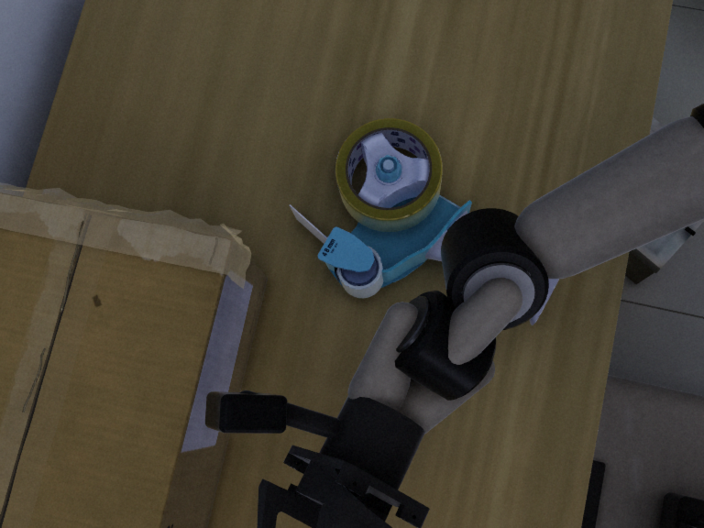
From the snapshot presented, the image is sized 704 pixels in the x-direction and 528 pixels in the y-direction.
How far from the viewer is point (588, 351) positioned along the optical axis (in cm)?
75.0

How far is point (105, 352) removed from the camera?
2.031 feet

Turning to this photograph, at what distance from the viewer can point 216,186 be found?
809 millimetres

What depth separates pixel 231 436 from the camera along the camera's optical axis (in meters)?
0.758

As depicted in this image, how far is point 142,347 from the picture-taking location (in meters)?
0.618

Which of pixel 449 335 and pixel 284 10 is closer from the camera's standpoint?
pixel 449 335

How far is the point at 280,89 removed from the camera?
2.710 feet

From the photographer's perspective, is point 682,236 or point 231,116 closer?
point 231,116

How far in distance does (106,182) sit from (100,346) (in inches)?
9.95

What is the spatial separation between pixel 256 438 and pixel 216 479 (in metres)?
0.051

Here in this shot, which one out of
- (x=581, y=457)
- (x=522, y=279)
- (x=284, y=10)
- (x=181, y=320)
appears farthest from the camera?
(x=284, y=10)

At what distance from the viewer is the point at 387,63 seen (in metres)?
0.823

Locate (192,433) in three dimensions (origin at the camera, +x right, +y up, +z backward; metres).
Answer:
(-0.124, -0.132, -0.627)

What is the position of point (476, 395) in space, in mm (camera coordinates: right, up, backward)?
(116, -122, -749)

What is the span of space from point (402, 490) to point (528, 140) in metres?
0.358

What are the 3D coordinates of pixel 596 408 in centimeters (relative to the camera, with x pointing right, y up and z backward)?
(22.4, -13.2, -73.9)

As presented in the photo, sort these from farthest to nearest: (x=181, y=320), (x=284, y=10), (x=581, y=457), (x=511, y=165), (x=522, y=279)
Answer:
(x=284, y=10), (x=511, y=165), (x=581, y=457), (x=181, y=320), (x=522, y=279)

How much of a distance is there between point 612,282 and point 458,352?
0.320 meters

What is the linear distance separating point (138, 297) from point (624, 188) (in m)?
0.367

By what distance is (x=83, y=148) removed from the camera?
0.828 meters

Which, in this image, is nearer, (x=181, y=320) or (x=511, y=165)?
(x=181, y=320)

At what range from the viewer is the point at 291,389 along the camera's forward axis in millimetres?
763

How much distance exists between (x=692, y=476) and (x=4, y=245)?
1.035 metres
